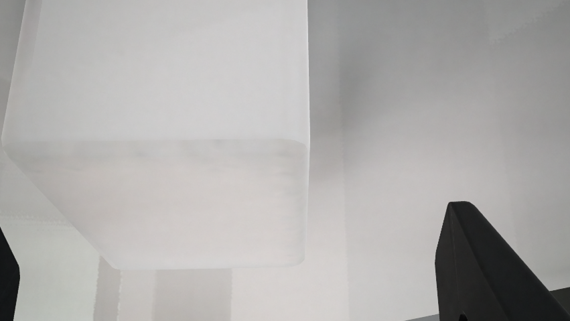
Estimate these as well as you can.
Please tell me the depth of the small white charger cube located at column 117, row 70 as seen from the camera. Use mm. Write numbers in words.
Seventy-two millimetres.
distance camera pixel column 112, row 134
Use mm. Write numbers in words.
Sixty-nine millimetres.
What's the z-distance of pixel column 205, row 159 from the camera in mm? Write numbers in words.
Seventy-one millimetres.
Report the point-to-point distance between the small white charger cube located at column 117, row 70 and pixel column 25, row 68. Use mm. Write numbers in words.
Ten millimetres.
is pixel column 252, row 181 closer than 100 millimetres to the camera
Yes.
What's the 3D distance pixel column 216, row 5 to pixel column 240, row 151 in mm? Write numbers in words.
Seventeen millimetres.
